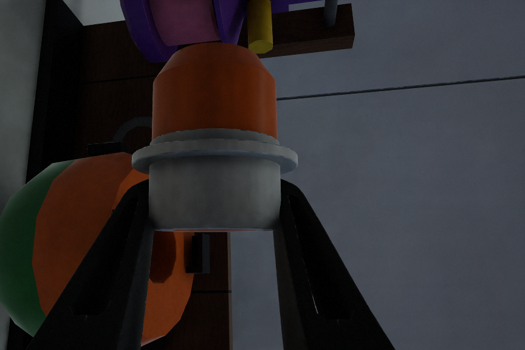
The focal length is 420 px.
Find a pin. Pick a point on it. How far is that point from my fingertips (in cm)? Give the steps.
Where the fingertips would meet: at (213, 195), depth ≈ 13.1 cm
Pin: at (259, 33), depth ≈ 29.0 cm
Ahead = object depth - fingertip depth = 29.0 - 13.1 = 15.9 cm
Right of the fingertips ≈ 3.2 cm
Down from the fingertips ≈ -10.4 cm
Distance = sqrt(ahead^2 + right^2 + down^2) = sqrt(15.9^2 + 3.2^2 + (-10.4)^2) = 19.3 cm
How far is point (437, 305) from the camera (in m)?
0.458
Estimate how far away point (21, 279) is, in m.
0.203
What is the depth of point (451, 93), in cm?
52.7
